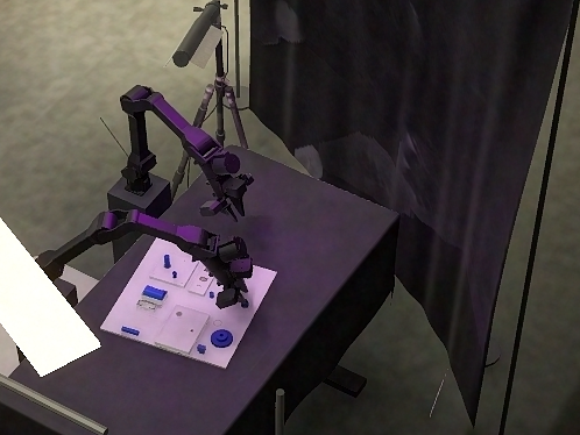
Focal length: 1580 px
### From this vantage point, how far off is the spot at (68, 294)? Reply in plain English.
Its depth is about 4.52 metres.

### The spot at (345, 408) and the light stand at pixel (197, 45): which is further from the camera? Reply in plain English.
It would be the spot at (345, 408).

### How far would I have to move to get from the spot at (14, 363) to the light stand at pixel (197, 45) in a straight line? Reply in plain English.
Estimated: 1.45 metres.

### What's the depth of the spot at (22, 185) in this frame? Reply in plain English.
Maybe 5.89 metres.

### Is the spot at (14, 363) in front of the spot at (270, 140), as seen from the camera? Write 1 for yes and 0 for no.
1

